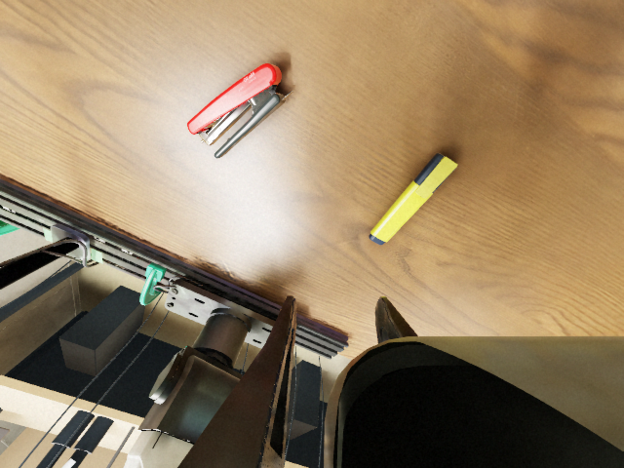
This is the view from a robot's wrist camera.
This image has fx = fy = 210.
point-to-point distance the spot at (423, 305)–the spot at (80, 63) (centimetres):
50
closer: the spot at (219, 12) or the spot at (154, 273):
spot at (219, 12)
the spot at (546, 230) camera range (centimetres):
24
